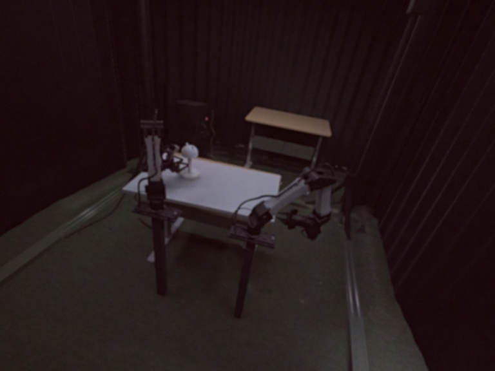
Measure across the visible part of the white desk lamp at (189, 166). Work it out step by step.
True size ≈ 20.6 cm
Edge pixels: (187, 180), (193, 145)
Size in the image = √((193 − 187)² + (180 − 145)²) = 36 px
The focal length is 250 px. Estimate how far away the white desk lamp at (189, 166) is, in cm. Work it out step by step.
Distance = focal length × true size ÷ size in the image = 250 × 20.6 ÷ 36 = 143.1 cm
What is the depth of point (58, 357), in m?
1.149
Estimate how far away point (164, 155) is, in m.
1.710
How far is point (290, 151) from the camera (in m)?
2.845
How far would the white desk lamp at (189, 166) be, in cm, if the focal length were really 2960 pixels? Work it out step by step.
Distance = focal length × true size ÷ size in the image = 2960 × 20.6 ÷ 36 = 1693.8 cm
